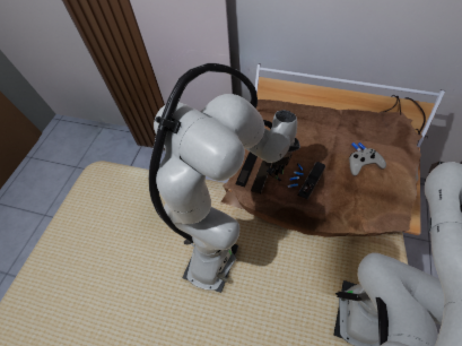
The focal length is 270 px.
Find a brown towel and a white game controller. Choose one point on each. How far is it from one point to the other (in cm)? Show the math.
Brown towel: pixel (386, 204), depth ≈ 114.6 cm
White game controller: pixel (375, 158), depth ≈ 117.0 cm
Offset across the image ≈ 19.8 cm
Depth offset = 117.0 − 114.6 = 2.4 cm
Straight-line distance = √(offset across the image² + depth offset²) = √(19.8² + 2.4²) = 19.9 cm
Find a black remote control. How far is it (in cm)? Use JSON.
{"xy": [316, 173], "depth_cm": 121.1}
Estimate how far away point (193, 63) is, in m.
1.546
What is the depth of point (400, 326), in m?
0.585
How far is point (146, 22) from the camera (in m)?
1.409
